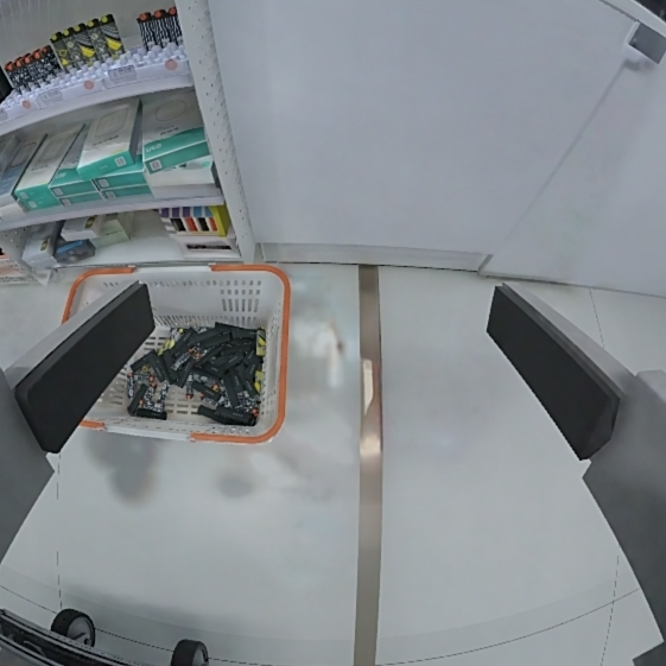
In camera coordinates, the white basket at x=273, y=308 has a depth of 0.756 meters.
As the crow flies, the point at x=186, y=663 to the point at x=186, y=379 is 0.659 meters.
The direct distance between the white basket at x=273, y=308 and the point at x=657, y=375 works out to 0.743 meters.
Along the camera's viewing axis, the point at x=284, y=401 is 0.585 meters out.
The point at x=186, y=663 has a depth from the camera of 0.461 meters.
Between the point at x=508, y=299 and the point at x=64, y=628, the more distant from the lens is the point at x=64, y=628.
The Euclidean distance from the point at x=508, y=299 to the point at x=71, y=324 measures 0.089 meters.
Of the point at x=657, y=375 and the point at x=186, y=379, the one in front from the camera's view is the point at x=657, y=375.
